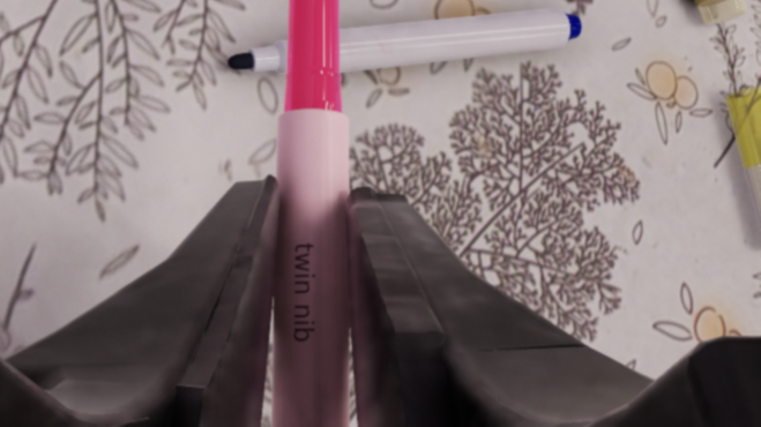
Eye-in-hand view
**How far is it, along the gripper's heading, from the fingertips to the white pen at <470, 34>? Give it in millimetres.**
It's 75 mm.

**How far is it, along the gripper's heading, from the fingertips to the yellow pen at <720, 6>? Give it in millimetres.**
It's 104 mm.

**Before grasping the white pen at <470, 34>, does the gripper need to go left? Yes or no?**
no

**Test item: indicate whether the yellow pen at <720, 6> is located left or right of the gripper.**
I'd say right.

